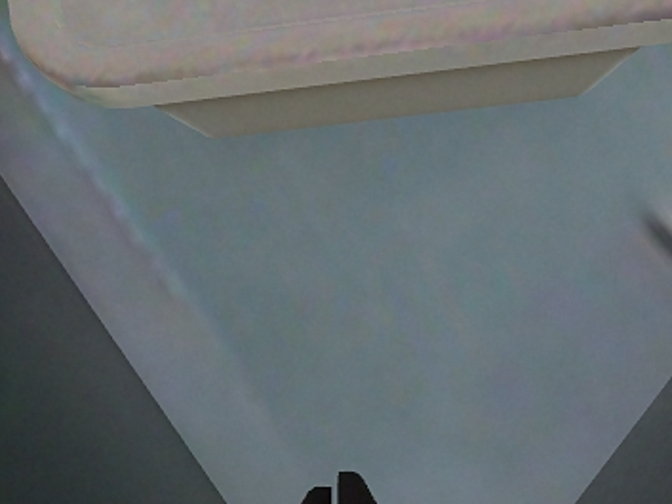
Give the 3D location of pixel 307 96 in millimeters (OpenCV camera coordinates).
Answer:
(-13, -71, 323)

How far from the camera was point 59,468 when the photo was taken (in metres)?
0.234

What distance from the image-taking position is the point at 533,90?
356 millimetres

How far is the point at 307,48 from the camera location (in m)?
0.246

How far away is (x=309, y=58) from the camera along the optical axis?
24.5 centimetres

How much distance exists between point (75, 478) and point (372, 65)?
0.170 meters

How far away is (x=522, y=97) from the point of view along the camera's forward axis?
0.371m

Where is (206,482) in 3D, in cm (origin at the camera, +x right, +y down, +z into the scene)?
(-6.4, 11.4, 36.5)

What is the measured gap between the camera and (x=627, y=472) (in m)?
0.278

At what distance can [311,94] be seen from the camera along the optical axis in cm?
32.1

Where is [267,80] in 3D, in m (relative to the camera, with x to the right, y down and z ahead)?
(-0.024, -0.061, 0.254)

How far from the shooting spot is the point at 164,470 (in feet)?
1.053

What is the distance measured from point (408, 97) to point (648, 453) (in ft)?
0.614

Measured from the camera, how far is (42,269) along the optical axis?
36.1 centimetres
